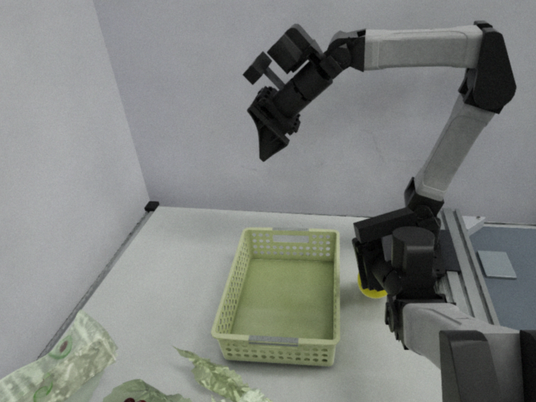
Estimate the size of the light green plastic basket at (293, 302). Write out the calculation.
True size ~ 21.0 cm
Edge pixels: (223, 292), (339, 298)
Size in the image = sqrt((339 - 223)**2 + (298 - 292)**2) = 116 px
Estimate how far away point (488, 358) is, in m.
0.30
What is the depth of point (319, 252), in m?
0.89
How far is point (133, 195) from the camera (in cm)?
108.2
